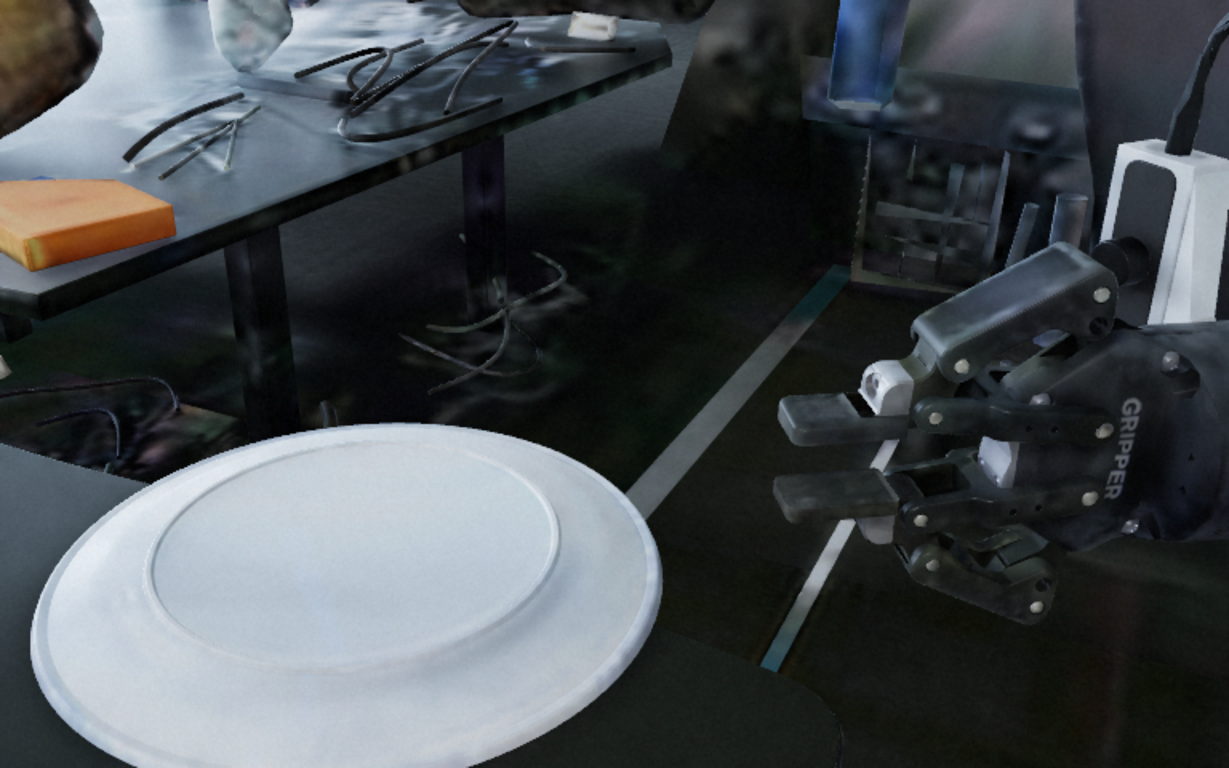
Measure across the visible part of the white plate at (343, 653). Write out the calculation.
Physical span ≈ 18.8 cm
Edges: (40, 596), (660, 596)
Apparent span = 660 - 40 = 620 px
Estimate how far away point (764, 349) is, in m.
2.23
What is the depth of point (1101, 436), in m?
0.37
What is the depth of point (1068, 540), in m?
0.40
